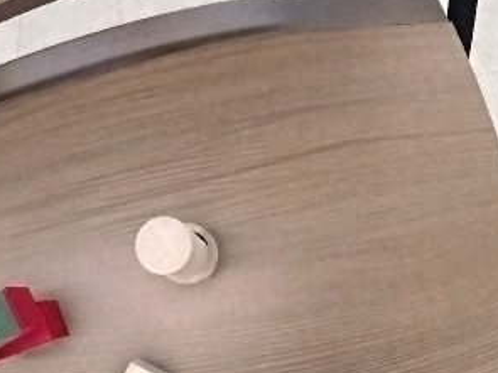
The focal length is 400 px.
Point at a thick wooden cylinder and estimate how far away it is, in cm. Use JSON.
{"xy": [169, 255], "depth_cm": 19.6}
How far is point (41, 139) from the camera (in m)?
0.304
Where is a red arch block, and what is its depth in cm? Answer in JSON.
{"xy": [53, 328], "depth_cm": 25.8}
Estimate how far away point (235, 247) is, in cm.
29.0
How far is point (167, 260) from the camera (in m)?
0.196
